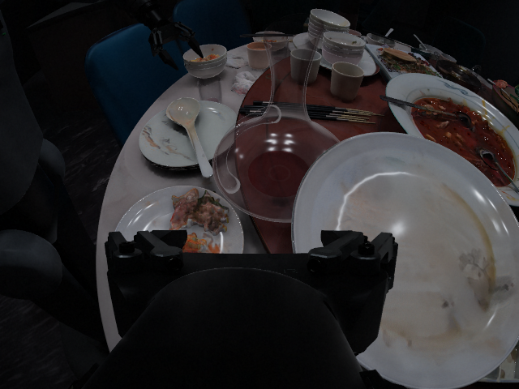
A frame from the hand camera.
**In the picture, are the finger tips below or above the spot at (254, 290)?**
above

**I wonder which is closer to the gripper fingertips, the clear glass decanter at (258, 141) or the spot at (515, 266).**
the clear glass decanter at (258, 141)

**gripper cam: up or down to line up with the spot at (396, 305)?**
down

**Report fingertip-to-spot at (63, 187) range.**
0.425 m

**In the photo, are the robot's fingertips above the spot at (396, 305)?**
yes

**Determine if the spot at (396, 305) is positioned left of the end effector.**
no

